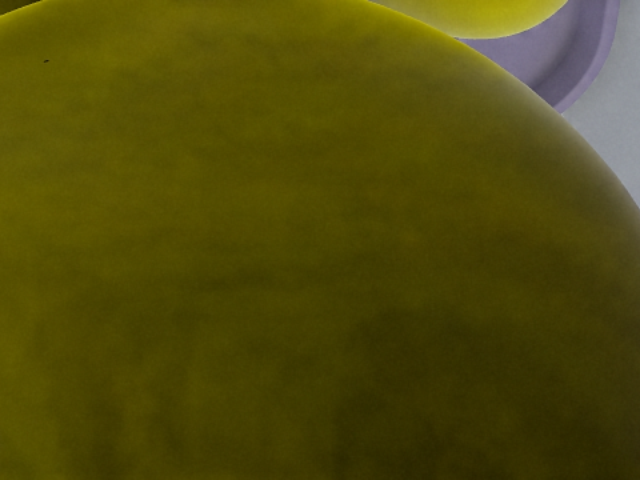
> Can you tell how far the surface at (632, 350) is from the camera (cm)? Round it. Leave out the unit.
6
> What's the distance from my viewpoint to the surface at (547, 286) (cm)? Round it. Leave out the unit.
6
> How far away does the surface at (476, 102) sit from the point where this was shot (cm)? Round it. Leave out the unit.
6
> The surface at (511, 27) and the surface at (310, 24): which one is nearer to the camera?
surface at (310, 24)
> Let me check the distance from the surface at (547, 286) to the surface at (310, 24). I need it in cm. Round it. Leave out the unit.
2
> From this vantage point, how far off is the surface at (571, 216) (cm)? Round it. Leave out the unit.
6
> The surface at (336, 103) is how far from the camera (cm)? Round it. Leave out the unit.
6
